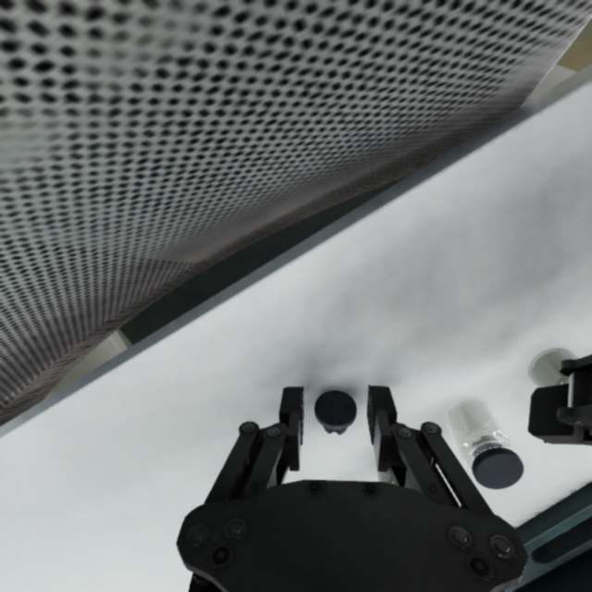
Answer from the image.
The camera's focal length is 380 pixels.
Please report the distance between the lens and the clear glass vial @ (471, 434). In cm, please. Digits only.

16.0

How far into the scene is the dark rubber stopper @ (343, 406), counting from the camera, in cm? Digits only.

17.1

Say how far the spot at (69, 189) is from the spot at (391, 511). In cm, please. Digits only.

12.6

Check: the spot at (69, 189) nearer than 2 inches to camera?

No

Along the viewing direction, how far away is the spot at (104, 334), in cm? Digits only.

27.1

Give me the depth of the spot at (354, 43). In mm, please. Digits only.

85

